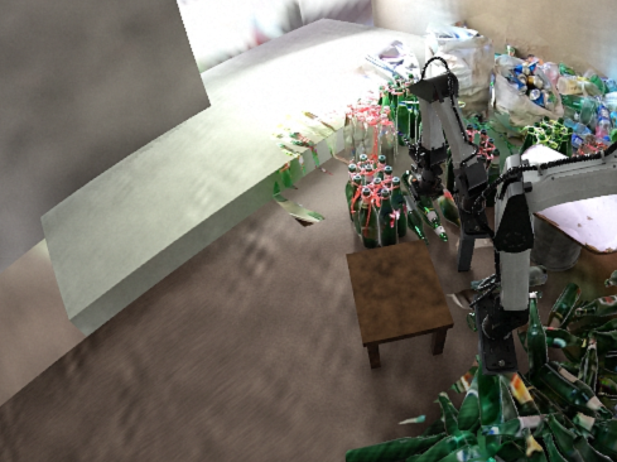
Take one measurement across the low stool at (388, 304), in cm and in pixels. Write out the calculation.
Real span ≈ 23.8 cm
Opposite edges: (357, 311), (443, 294)
Apparent span = √((443 - 357)² + (311 - 294)²) = 88 px
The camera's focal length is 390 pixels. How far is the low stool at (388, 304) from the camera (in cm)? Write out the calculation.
Depth = focal length × real span / apparent span = 390 × 23.8 / 88 = 105.5 cm
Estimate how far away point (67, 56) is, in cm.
148.5
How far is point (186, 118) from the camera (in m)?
2.135
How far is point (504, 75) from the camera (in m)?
1.680
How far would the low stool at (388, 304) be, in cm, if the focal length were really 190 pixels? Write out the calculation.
Depth = focal length × real span / apparent span = 190 × 23.8 / 88 = 51.4 cm
